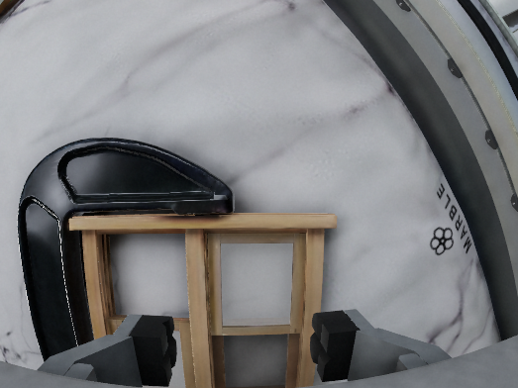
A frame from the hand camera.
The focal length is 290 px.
<question>Is the gripper going to be short of point (209, 74) even after moving 30 mm in the direction it points?</question>
<answer>Yes.</answer>
<question>Compute the x-y correction (tool frame, no approach) needed to point the gripper at point (72, 62). I need it in mm.</question>
<answer>left: 109; up: 136</answer>
<question>How far does the TCP still need to travel forward to reach the level of point (72, 62)? I need it in mm. Digits only.</question>
<answer>76</answer>
<question>What distance separates point (258, 64) from the camera? I need it in mm. Digits only.</question>
<answer>143</answer>
<question>In the camera on the hand, point (209, 74) is how much up or down from the gripper center line? I need it in mm.</question>
<answer>up: 114</answer>
<question>State whether point (258, 64) appears left or right of the gripper.</question>
<answer>right</answer>
<question>left or right to line up w/ point (209, 74)?</question>
<answer>left</answer>
